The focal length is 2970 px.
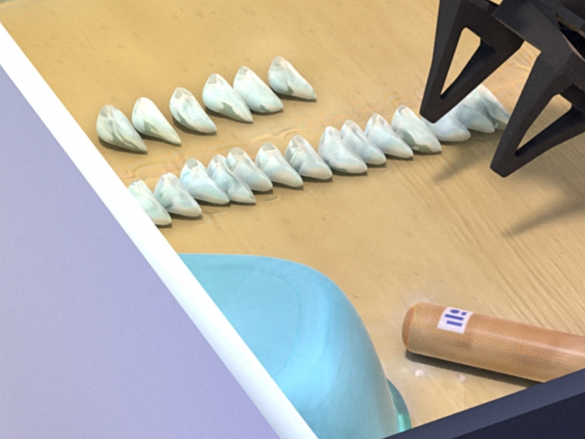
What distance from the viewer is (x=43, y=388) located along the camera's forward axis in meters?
0.942

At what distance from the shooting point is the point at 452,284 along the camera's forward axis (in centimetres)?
176.8

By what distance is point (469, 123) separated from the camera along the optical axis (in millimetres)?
1881

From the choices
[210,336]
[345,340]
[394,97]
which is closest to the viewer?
[210,336]

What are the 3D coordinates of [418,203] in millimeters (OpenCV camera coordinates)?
(78, -10, 1833)

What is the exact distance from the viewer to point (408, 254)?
179.3 cm

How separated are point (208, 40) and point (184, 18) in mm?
33

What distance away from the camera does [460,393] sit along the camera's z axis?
5.539 ft

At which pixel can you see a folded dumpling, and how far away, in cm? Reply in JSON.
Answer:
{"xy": [185, 103], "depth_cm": 189.5}

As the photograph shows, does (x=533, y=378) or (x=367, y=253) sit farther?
(x=367, y=253)

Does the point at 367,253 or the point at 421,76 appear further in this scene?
the point at 421,76

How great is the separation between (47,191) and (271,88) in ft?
3.561

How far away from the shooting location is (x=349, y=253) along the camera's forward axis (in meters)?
1.798

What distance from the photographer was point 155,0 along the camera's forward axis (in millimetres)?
2034

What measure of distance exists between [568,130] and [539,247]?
7.8cm

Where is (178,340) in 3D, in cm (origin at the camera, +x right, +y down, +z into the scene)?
(-3.0, 3.2, 78.3)

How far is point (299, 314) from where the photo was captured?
1.598 m

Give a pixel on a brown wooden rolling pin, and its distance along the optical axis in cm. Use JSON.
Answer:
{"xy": [506, 344], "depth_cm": 167.8}

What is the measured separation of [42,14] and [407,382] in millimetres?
468
